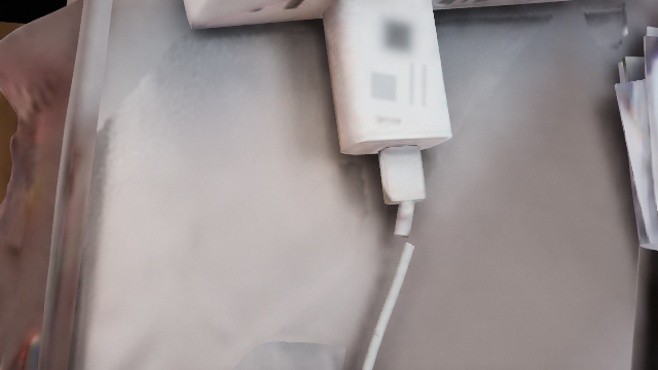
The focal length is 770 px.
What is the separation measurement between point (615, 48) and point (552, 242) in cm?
10.1

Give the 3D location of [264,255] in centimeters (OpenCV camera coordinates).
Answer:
(-2.2, 2.5, 26.7)

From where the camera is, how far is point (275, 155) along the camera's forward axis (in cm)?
27.6

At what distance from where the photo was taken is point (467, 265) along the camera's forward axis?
29.8cm

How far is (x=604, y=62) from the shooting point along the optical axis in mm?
347

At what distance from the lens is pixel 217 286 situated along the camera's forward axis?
25.9cm

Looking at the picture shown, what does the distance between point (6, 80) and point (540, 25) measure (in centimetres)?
22.3

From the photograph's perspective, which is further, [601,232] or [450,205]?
[601,232]

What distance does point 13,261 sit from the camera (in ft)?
0.920

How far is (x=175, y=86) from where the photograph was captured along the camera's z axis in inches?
10.52

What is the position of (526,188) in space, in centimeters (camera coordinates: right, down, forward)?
(8.2, 0.1, 31.6)

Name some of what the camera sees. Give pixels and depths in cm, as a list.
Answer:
- white phone charger (408, 94): 27.6 cm

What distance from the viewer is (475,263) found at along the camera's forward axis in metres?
0.300

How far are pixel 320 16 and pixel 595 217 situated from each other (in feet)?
0.476

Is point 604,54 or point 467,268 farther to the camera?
point 604,54

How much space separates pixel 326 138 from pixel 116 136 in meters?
0.076

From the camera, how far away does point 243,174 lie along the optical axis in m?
0.270
